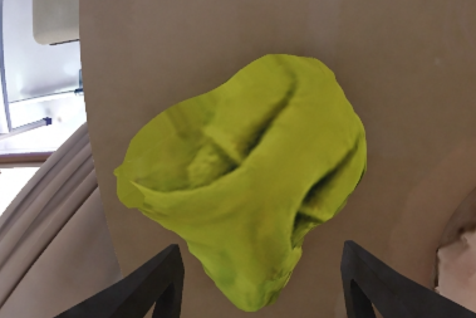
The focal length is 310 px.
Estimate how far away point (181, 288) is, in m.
0.11
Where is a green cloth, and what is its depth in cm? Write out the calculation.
Location: (246, 220)
Edges: (186, 240), (335, 75)
Apparent span = sqrt((335 - 186)**2 + (240 - 75)**2) = 222 px
True span ~ 11.4 cm
Depth = focal length * true span / apparent span = 310 * 11.4 / 222 = 15.9 cm
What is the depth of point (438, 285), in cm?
20.6
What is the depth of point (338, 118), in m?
0.14
